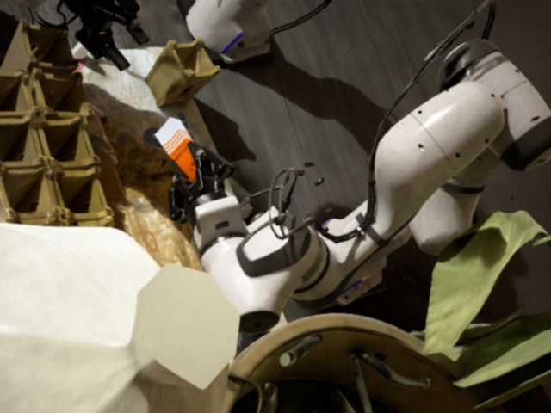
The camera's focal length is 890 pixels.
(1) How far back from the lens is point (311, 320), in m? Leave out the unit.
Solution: 1.15
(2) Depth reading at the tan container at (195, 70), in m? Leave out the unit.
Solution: 1.82
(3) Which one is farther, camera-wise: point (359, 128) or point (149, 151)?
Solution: point (359, 128)
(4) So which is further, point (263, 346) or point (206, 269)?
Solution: point (206, 269)
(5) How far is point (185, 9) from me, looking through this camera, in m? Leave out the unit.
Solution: 2.01
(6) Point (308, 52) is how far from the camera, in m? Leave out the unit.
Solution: 2.23
